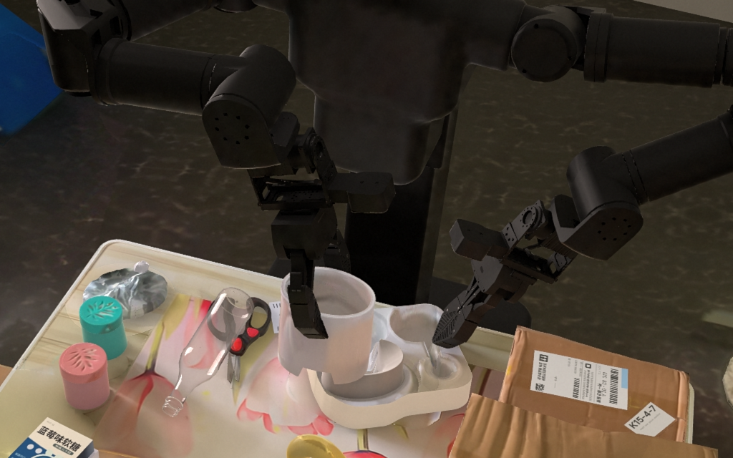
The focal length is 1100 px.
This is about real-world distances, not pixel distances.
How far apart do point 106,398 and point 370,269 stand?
632 millimetres

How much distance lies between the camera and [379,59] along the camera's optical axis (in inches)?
59.71

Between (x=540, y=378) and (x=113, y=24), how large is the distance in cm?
70.7

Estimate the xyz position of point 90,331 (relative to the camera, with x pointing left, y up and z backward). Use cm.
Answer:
(39.8, -14.8, -158.7)

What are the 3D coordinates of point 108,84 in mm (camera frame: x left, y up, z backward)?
(304, 170, -1298)

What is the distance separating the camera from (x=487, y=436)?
1.288 meters

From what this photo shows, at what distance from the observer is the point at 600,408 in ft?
4.680

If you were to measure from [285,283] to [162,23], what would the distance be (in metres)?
0.386

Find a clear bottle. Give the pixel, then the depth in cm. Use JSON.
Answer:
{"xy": [215, 342], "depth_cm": 159.6}

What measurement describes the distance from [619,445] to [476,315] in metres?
0.341

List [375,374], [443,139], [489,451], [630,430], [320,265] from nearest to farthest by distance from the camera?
[489,451], [630,430], [375,374], [443,139], [320,265]

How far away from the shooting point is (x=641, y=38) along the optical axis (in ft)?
4.676

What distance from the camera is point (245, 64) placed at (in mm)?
1263

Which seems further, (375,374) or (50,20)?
(375,374)

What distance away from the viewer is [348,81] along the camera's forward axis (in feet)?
5.119

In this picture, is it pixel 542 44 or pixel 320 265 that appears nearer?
pixel 542 44

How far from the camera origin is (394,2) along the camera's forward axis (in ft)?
4.776

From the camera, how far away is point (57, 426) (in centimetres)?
144.1
